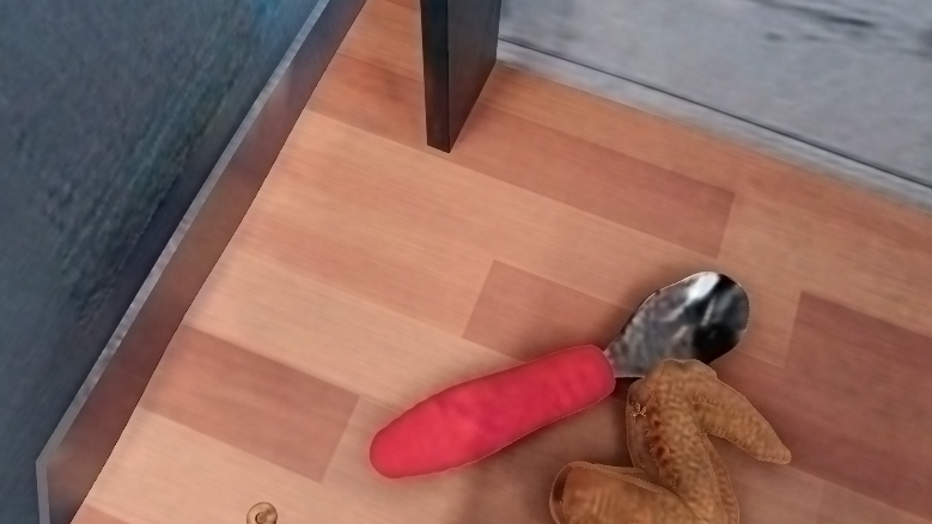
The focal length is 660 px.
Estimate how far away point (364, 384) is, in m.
0.211
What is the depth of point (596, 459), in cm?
20.6
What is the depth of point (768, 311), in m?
0.225
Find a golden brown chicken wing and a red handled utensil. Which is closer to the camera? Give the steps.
Golden brown chicken wing: pixel (622, 504), depth: about 17.7 cm
Red handled utensil: pixel (686, 333), depth: about 21.9 cm
Comparison: 17.7 < 21.9
Closer: golden brown chicken wing
